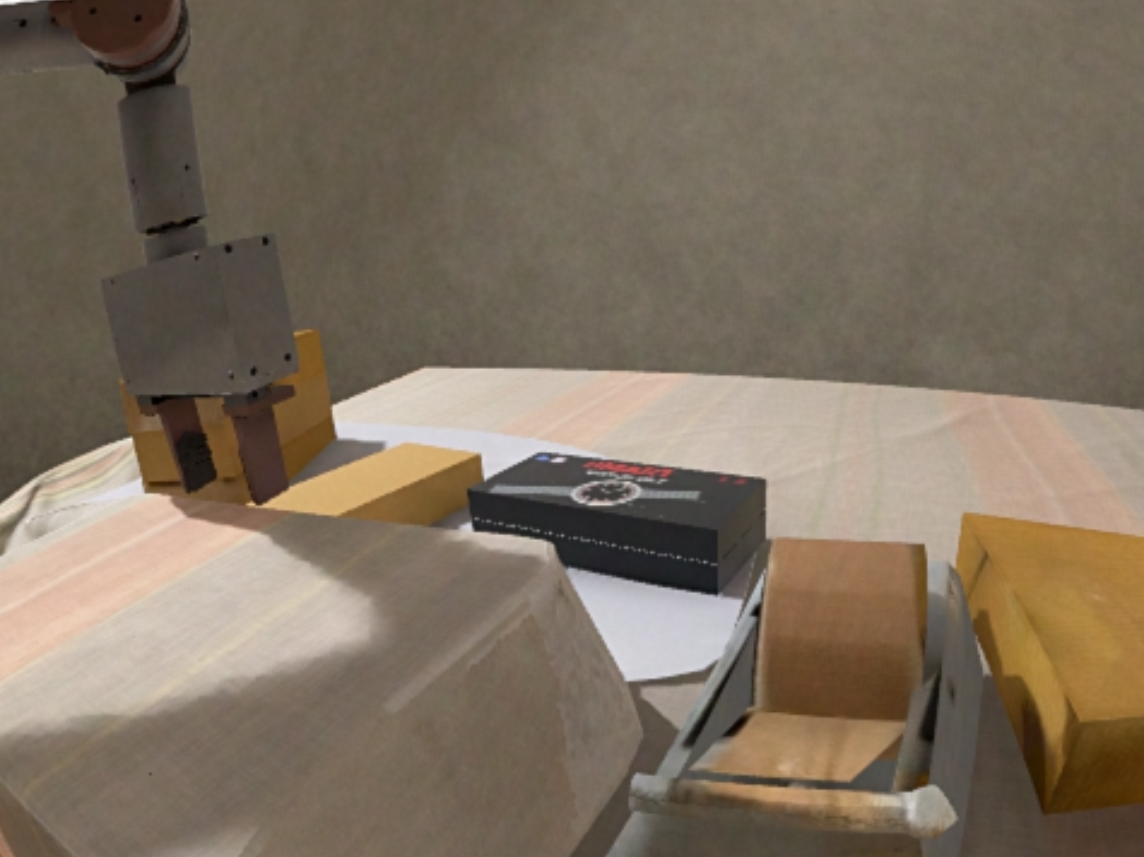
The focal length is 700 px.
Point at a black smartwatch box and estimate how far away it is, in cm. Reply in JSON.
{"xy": [579, 487], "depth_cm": 48.0}
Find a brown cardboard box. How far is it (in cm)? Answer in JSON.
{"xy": [1101, 696], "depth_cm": 17.0}
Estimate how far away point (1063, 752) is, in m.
0.172
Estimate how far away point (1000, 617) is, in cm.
25.1
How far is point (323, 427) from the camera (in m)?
0.751
